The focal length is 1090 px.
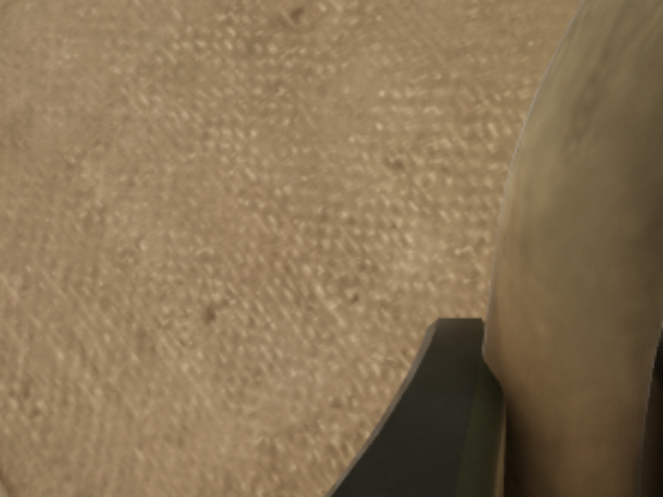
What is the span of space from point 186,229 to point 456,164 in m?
0.056

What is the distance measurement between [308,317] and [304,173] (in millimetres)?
27

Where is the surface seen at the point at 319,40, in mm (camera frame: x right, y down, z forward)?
(-2, -39, 203)

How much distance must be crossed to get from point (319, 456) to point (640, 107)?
14.7cm

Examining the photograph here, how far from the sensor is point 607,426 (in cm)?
7.9

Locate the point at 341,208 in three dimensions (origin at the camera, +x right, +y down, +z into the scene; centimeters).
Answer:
(0.2, -0.8, 20.5)

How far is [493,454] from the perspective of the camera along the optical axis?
7.4 cm

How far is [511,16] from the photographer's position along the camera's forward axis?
0.191 meters

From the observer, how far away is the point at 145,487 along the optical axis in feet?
0.729

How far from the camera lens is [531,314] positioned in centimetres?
7.9

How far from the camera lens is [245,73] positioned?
8.22 inches

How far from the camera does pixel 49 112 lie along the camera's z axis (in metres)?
0.222

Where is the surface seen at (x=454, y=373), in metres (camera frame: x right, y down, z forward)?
(0.010, 0.010, 0.085)

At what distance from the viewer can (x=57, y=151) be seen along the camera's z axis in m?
0.223

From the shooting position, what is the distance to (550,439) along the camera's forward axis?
80 millimetres

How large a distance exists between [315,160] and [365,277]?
24 mm

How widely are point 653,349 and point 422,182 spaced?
0.121m
